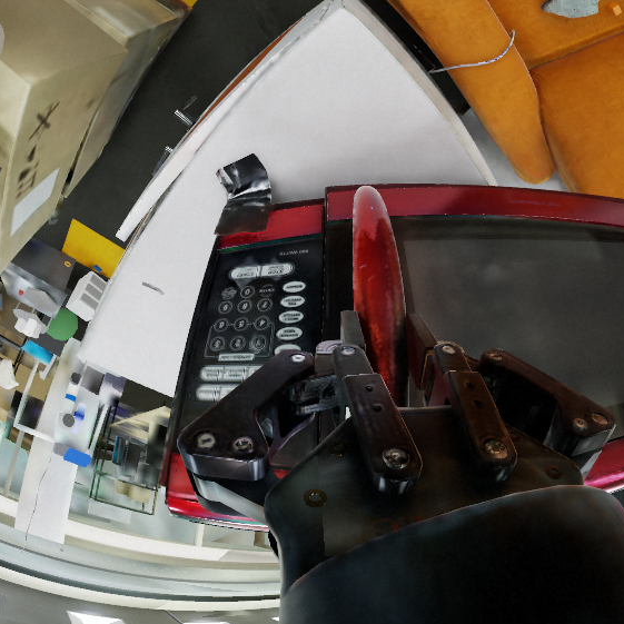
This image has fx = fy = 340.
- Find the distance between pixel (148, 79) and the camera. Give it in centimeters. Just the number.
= 108.6
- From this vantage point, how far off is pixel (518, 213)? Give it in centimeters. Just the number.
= 24.2
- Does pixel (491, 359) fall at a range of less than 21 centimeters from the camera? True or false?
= True.
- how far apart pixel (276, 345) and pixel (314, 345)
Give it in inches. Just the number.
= 1.0
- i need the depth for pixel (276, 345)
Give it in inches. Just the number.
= 8.9
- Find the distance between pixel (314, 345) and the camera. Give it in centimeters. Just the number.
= 22.0
